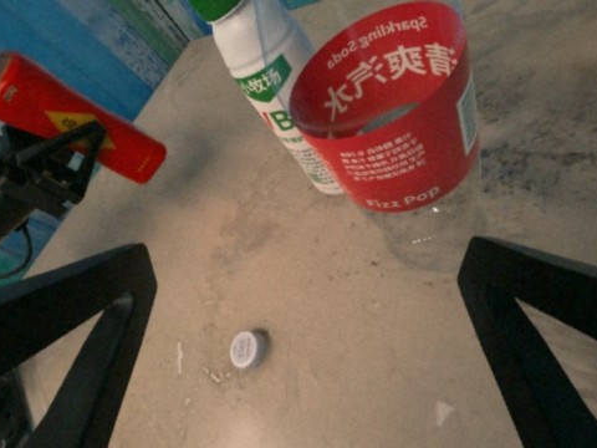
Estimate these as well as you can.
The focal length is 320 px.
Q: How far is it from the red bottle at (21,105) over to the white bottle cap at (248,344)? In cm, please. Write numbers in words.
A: Twenty-nine centimetres.
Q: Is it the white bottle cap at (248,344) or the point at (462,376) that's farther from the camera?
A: The white bottle cap at (248,344).
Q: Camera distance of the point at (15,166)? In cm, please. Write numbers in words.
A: Thirty centimetres.
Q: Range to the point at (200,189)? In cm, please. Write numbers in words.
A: Forty-four centimetres.
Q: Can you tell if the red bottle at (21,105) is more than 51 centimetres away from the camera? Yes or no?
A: No.
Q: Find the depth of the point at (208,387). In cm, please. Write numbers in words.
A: Twenty-eight centimetres.
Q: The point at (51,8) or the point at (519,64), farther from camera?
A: The point at (51,8).
